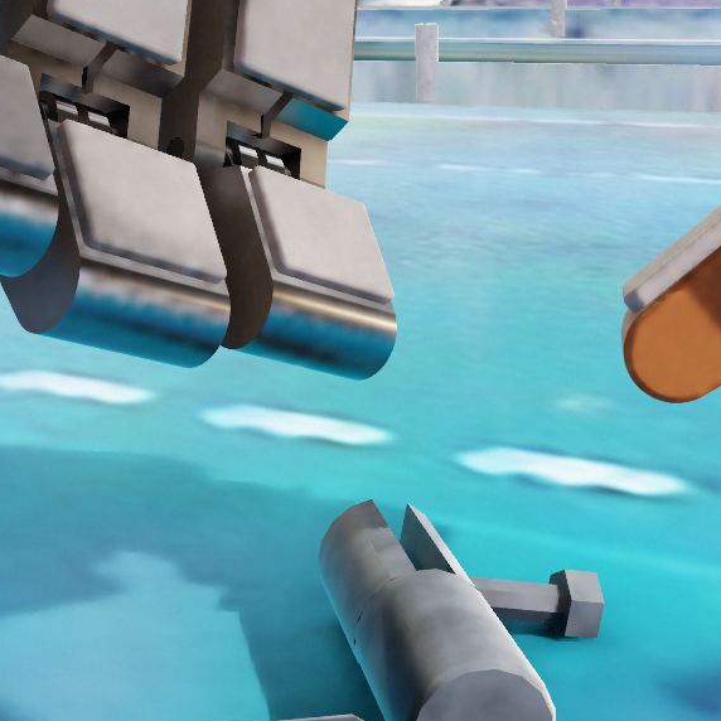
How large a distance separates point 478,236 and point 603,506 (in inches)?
12.78

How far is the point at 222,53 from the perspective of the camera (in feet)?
0.82

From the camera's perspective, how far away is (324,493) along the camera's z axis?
0.33 meters

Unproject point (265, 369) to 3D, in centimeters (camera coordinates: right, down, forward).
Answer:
(-2.8, 0.3, 43.2)

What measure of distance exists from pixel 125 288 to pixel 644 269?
0.09 metres

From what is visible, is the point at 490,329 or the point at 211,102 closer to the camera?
the point at 211,102

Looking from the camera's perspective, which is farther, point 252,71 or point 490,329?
point 490,329

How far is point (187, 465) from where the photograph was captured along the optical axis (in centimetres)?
35.2

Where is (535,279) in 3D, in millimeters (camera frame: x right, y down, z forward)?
(64, -30, 546)

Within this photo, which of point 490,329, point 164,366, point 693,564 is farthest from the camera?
point 490,329

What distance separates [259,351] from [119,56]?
0.05m

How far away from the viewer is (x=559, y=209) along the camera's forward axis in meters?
0.69

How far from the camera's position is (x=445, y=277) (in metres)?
0.55

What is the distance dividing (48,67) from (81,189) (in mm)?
32

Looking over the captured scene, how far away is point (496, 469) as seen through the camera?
0.34 meters

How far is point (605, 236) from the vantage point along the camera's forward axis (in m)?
0.63

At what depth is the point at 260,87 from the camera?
0.840 ft
